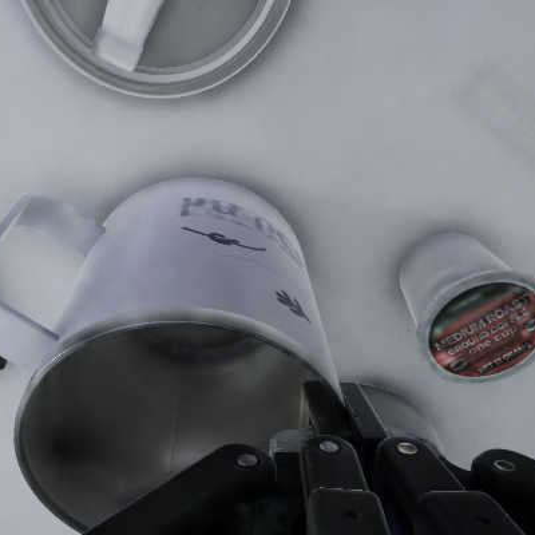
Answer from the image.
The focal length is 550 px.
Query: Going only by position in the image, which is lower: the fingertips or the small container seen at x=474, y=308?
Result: the fingertips
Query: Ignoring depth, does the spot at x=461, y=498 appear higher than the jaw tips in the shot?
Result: no
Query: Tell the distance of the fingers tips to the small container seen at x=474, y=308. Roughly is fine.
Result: 7 centimeters
